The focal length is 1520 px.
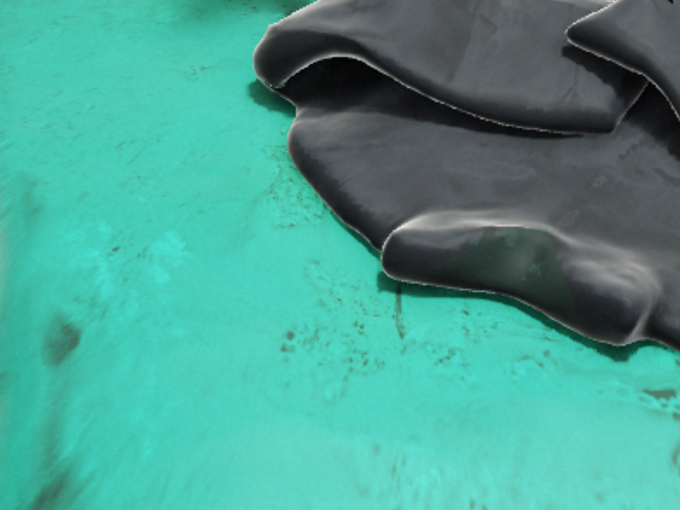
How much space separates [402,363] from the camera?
3.489ft

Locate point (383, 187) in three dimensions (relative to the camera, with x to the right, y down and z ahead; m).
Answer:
(0.034, -0.053, 1.189)

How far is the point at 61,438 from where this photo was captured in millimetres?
1033

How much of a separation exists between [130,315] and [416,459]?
0.808ft

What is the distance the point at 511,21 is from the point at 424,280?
0.275 meters

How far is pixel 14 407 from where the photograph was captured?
1063mm

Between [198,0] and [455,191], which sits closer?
[455,191]

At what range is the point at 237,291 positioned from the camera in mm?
1117

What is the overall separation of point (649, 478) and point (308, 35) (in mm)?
480

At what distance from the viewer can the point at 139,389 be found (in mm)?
1051

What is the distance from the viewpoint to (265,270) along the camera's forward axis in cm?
113.6

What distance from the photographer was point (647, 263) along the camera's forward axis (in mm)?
1103

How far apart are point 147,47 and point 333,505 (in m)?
0.574

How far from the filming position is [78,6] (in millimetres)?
1454

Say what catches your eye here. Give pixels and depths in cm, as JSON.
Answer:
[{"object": "black jacket", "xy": [580, 21], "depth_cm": 122.2}]

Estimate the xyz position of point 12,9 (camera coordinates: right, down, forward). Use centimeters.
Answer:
(-30.9, -23.2, 145.6)

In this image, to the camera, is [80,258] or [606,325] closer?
[606,325]

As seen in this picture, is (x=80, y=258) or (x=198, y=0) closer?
(x=80, y=258)
